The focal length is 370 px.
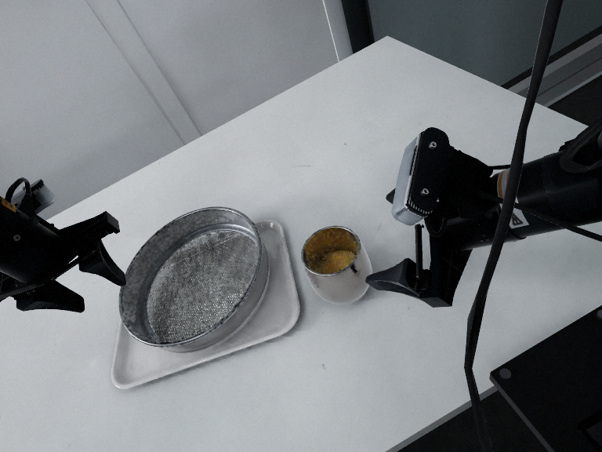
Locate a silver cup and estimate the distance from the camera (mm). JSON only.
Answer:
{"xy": [352, 278], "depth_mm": 389}

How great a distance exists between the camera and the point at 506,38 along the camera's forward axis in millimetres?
1602

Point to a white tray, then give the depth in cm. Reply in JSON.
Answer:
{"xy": [269, 317], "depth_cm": 45.8}

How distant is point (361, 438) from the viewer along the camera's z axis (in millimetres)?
345

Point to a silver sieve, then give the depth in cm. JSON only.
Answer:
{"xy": [149, 268], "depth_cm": 54.9}

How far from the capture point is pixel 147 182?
76.1 cm

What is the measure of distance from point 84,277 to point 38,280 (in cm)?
28.5

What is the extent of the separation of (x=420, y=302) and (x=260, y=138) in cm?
46.6

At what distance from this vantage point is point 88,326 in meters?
0.552

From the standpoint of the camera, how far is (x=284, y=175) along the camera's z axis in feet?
2.075

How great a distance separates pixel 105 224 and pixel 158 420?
0.757ft

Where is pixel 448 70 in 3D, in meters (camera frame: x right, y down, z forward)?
(0.273, -0.288, 0.677)

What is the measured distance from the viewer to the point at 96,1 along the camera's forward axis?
3.097 feet

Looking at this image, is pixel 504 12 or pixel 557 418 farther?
pixel 504 12

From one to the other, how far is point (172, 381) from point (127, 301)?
12.7cm

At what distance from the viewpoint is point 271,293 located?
480mm

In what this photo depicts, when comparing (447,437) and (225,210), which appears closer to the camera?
(225,210)

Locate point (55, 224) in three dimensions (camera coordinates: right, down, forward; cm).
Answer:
(-51.8, -0.2, 77.1)

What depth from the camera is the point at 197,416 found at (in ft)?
1.342

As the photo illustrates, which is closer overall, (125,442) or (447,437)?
(125,442)
